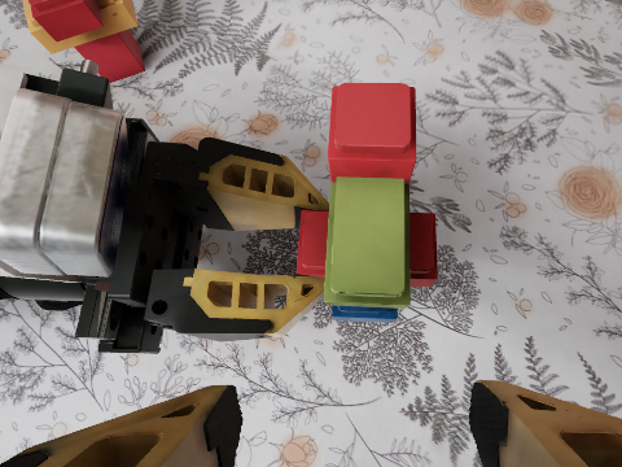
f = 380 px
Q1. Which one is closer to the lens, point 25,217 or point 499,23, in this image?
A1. Point 25,217.

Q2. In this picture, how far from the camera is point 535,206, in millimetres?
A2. Around 247 millimetres.

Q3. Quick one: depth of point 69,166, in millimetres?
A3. Around 98 millimetres.

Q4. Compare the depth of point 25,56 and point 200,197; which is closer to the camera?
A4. Point 200,197.

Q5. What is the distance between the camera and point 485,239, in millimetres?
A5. Around 244 millimetres.

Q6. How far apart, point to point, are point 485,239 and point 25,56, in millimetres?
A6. Around 396 millimetres.

